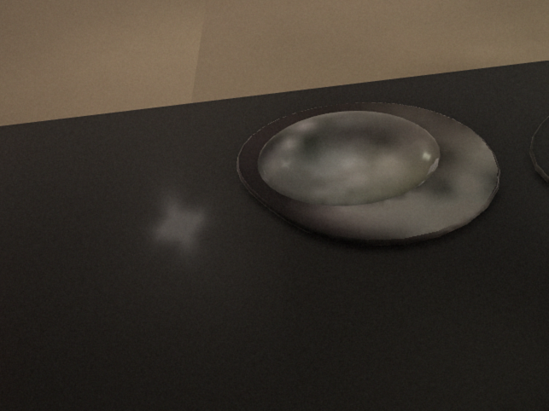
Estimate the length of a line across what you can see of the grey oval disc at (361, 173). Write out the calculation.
Actual span ≈ 6.8 cm
Edges: (239, 173), (499, 173)
Apparent span = 499 - 239 = 260 px
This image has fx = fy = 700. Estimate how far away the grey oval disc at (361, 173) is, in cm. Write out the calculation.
Distance = focal length × actual span / apparent span = 700 × 6.8 / 260 = 18.3 cm
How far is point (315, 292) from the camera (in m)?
0.15
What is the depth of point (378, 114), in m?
0.21
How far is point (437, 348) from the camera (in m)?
0.13
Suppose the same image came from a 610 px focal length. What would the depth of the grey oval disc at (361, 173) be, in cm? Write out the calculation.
Distance = focal length × actual span / apparent span = 610 × 6.8 / 260 = 16.0 cm
